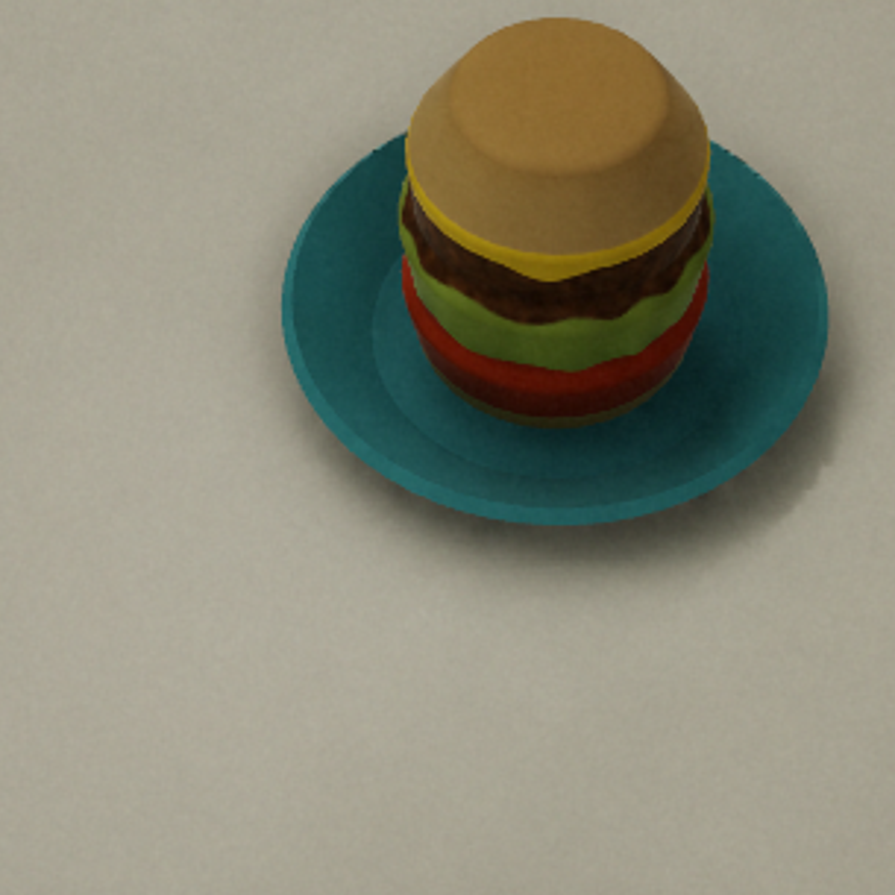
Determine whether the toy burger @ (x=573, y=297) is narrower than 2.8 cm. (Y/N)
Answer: N
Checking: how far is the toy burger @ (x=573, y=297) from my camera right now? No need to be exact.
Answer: About 36 cm.
